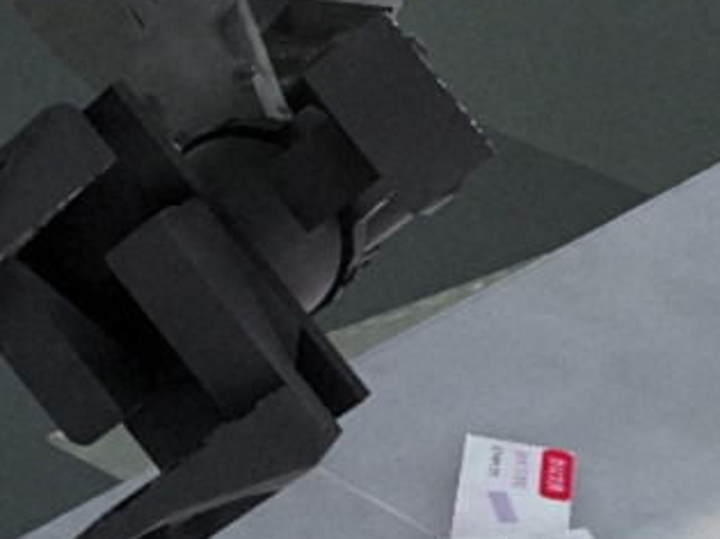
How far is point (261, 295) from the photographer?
0.476m

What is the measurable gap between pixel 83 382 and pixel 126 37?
0.476 feet

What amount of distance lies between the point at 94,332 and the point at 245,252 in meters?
0.047

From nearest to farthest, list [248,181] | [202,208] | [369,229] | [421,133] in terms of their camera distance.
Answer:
[421,133]
[202,208]
[248,181]
[369,229]

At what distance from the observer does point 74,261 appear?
497 mm

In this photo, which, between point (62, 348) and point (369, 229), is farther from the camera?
point (369, 229)

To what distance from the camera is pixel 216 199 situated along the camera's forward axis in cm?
48.0

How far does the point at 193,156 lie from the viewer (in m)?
0.522

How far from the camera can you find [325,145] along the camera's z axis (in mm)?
473

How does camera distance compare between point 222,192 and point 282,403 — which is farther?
point 222,192

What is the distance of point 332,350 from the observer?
1.580 ft

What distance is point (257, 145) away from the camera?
1.732 ft

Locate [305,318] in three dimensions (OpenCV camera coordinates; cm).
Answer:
(-1.4, 1.2, 48.0)

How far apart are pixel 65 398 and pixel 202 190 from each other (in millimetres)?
65

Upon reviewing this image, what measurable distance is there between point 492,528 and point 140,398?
0.180 meters

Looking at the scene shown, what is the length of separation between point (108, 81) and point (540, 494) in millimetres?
203

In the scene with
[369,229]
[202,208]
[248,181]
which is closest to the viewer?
[202,208]

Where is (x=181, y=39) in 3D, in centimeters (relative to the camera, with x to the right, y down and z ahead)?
(-5.4, -7.0, 57.4)

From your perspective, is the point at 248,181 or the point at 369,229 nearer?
the point at 248,181

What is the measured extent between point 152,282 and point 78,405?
0.044 meters

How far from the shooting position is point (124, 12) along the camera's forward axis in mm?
587

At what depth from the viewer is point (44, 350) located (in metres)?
0.483

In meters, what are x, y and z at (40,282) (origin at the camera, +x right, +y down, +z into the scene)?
(-0.082, 0.003, 0.484)
